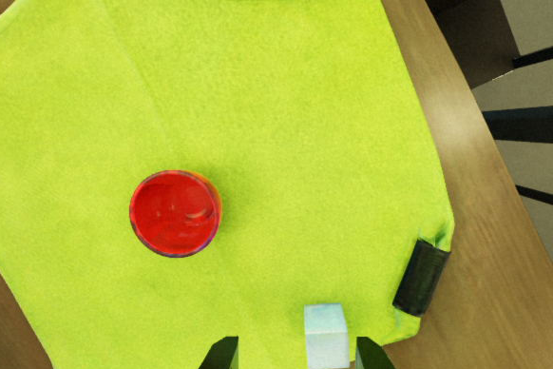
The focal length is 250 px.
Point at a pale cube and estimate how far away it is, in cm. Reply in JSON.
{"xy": [325, 338], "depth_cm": 13.9}
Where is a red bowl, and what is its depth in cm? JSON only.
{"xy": [183, 218], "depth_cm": 15.3}
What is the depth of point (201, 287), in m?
0.163
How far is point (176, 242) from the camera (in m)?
0.141
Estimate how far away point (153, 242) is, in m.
0.133
